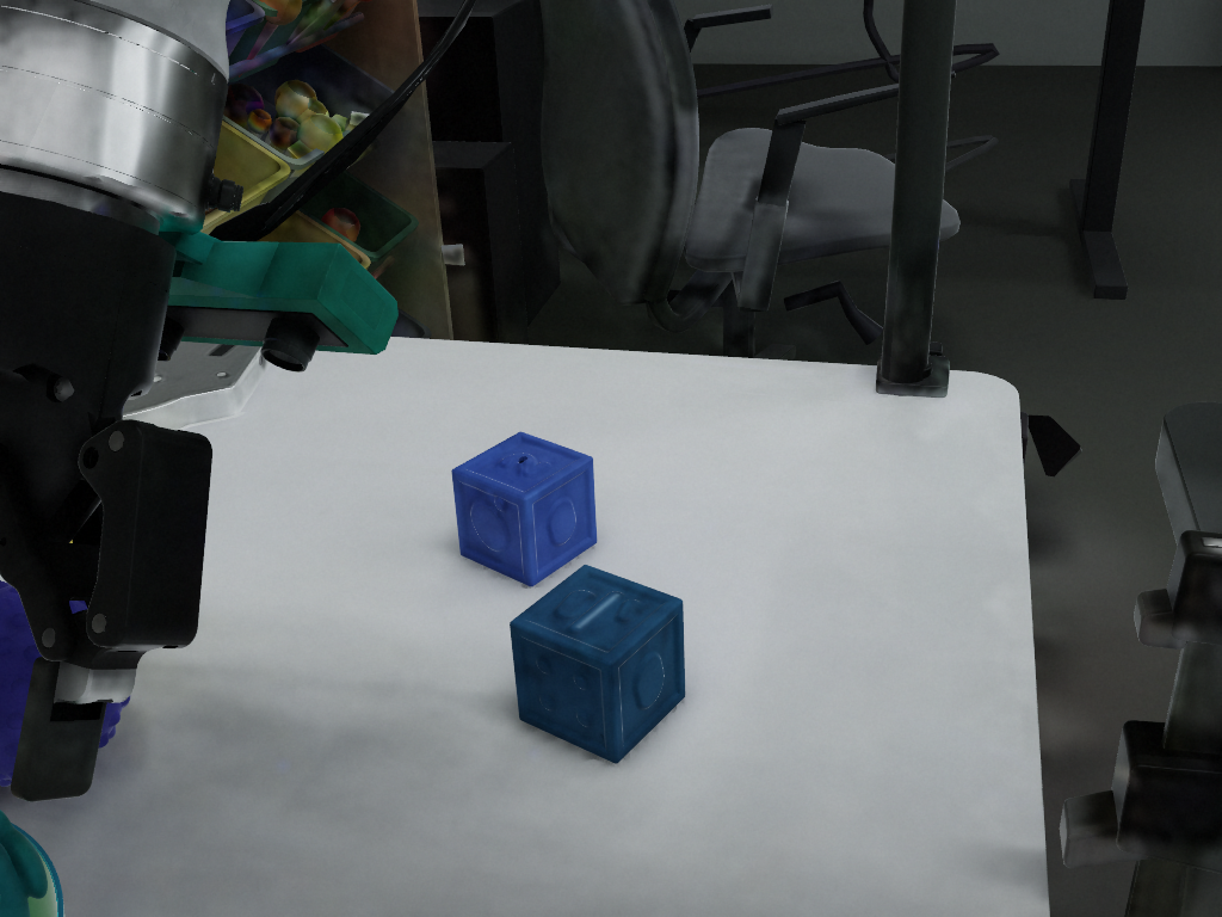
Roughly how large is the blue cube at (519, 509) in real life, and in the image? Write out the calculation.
Physical size ≈ 7.4 cm
Edge pixels: (455, 516), (595, 501)
Apparent size = √((595 − 455)² + (516 − 501)²) = 141 px
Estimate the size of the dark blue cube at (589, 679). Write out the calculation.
Physical size ≈ 7.4 cm
Edge pixels: (567, 741), (626, 579)
Apparent size = √((626 − 567)² + (741 − 579)²) = 172 px
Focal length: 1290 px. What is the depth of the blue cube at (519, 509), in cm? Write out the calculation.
Distance = focal length × physical size / apparent size = 1290 × 7.4 / 141 = 67.7 cm
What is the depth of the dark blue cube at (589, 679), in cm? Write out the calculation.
Distance = focal length × physical size / apparent size = 1290 × 7.4 / 172 = 55.5 cm
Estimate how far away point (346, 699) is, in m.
0.593
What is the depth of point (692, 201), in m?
1.933
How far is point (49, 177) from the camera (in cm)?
35.8
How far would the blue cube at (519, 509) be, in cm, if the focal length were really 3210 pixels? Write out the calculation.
Distance = focal length × physical size / apparent size = 3210 × 7.4 / 141 = 168.5 cm
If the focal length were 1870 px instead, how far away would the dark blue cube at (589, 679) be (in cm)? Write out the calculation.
Distance = focal length × physical size / apparent size = 1870 × 7.4 / 172 = 80.5 cm
